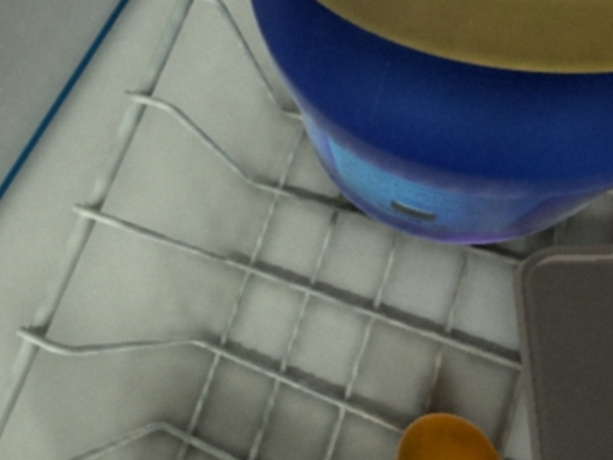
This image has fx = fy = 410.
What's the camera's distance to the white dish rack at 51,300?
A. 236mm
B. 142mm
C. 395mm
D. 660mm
B
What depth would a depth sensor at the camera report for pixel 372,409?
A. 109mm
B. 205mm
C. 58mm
B
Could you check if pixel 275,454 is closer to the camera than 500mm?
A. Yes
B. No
A
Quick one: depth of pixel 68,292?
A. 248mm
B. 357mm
A
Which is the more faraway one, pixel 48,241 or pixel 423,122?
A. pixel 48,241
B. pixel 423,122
A
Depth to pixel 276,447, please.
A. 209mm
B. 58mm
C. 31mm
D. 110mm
A
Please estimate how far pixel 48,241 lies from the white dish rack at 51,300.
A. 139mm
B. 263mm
A
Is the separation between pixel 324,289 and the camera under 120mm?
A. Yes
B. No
B
